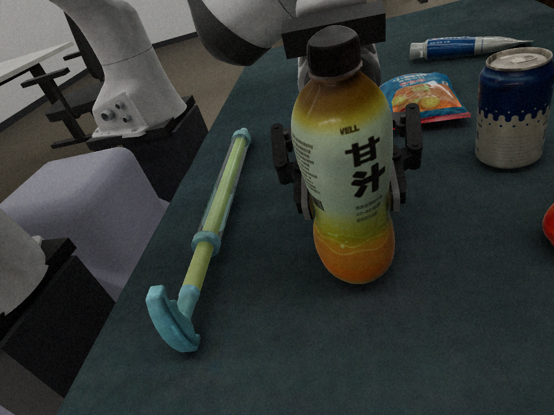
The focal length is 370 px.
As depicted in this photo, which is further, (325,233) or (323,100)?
(325,233)

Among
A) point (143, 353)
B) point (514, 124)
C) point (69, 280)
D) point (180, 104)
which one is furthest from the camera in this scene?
point (180, 104)

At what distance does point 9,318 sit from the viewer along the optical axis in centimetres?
42.5

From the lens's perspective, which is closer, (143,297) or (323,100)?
(323,100)

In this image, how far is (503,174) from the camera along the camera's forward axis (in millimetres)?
402

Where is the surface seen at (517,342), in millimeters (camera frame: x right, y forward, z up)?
(171, 261, -96)

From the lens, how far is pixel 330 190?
0.252 meters

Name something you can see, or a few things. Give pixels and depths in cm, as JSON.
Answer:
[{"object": "drink bottle", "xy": [348, 192], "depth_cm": 24.9}, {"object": "long toy", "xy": [169, 311], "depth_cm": 29.5}]

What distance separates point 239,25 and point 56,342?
44.2cm

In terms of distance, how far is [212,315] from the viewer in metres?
0.357

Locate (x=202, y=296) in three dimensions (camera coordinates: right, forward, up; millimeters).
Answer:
(-77, 381, -91)

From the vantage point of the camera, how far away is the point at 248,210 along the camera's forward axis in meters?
0.480

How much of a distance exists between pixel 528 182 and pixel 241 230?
0.317m

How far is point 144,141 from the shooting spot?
2.665ft

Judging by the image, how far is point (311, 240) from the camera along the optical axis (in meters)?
0.402

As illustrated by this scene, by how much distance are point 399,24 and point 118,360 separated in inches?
39.06

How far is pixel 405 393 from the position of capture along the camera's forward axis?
0.255 metres

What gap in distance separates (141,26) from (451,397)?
79.1 centimetres
